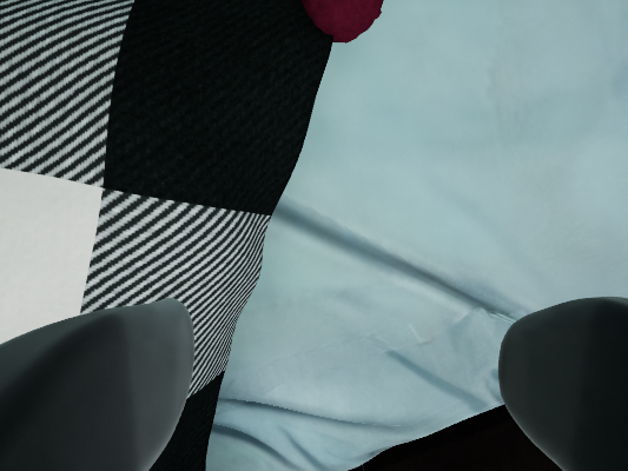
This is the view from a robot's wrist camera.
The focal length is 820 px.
The distance from the camera to the point at [243, 126] is ten inches.
Relative to the camera, the point at [622, 337] sits at a depth of four inches.
Comparing the point at [425, 442] with the point at [193, 294], the nearer to the camera is the point at [193, 294].
Relative to the camera, the point at [26, 81] sits at a depth of ten inches.
Measured in 3D, the distance from the point at [243, 126] to the point at [622, 337] is seven inches.
Judging by eye, the point at [31, 314] is nine inches from the camera.
